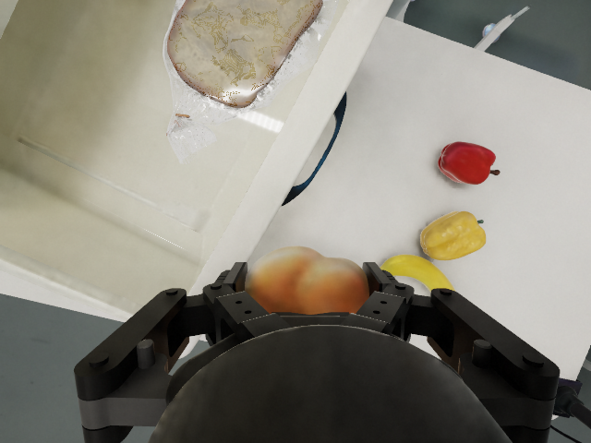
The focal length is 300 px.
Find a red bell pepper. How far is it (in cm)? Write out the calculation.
Position in the image: (469, 166)
Endpoints: (466, 183), (472, 143)
Span in pixels = √((472 − 466)² + (183 − 143)²) = 40 px
True span ≈ 6.3 cm
Distance = focal length × true span ÷ span in pixels = 300 × 6.3 ÷ 40 = 47.2 cm
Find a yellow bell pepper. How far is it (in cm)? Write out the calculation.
Position in the image: (464, 230)
Endpoints: (445, 215), (462, 257)
Span in pixels = √((462 − 445)² + (257 − 215)²) = 45 px
True span ≈ 7.2 cm
Distance = focal length × true span ÷ span in pixels = 300 × 7.2 ÷ 45 = 48.0 cm
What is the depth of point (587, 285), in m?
0.563
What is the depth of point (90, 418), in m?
0.083
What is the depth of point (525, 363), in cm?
8.6
